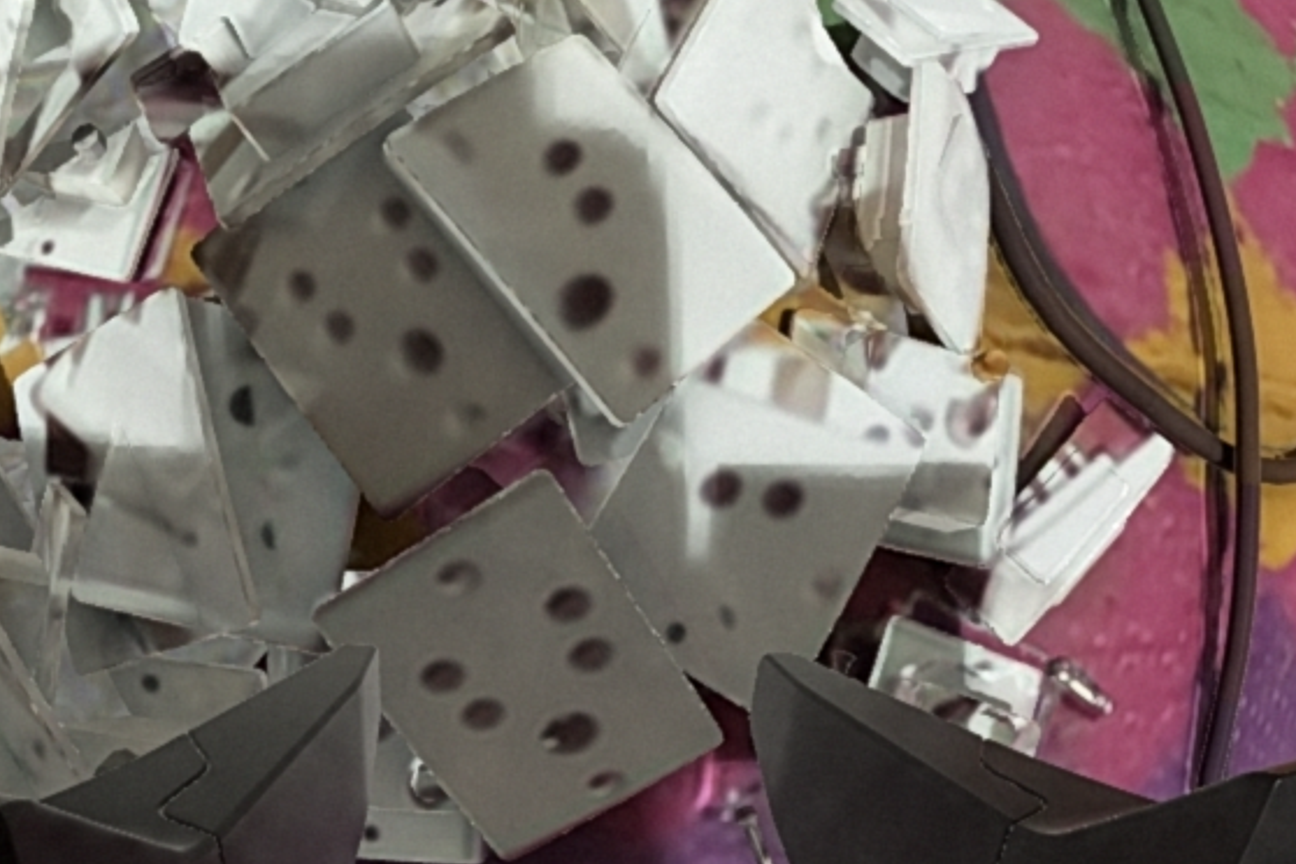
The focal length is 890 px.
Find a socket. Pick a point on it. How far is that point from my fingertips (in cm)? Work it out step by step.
Where the fingertips would meet: at (569, 693), depth ≈ 10.7 cm
Socket: at (519, 670), depth ≈ 13.5 cm
Forward = object depth − fingertip depth = 13.5 − 10.7 = 2.8 cm
Right of the fingertips ≈ -0.6 cm
Down from the fingertips ≈ 0.4 cm
Total distance = √(forward² + right² + down²) = √(2.8² + (-0.6)² + 0.4²) = 2.9 cm
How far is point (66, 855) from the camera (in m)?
0.04
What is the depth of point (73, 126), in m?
0.15
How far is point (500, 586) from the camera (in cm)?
13.2
